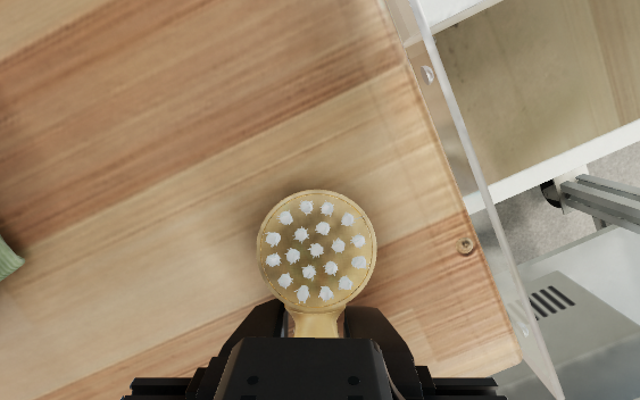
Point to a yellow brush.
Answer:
[293,252]

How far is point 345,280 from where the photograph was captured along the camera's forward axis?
0.108 meters

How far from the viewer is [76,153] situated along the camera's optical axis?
5.44 inches

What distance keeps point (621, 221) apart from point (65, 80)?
0.593 metres

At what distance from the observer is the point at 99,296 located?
0.499 feet

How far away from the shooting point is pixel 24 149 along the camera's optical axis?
0.452ft

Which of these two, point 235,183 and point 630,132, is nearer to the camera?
point 235,183

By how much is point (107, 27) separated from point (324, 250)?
10.4 cm

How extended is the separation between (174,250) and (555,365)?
399 millimetres

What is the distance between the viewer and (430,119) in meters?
0.136

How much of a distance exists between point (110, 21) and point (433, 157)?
121 mm

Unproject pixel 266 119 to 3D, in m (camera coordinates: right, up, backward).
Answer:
(-0.019, 0.029, -0.136)

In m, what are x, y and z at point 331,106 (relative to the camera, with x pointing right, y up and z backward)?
(0.004, 0.034, -0.135)

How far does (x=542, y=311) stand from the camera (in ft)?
1.459

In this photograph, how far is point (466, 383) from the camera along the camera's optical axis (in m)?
0.099

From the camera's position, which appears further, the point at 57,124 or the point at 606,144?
the point at 606,144

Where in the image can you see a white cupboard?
(505, 192)

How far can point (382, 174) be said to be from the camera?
0.463 ft

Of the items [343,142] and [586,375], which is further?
[586,375]
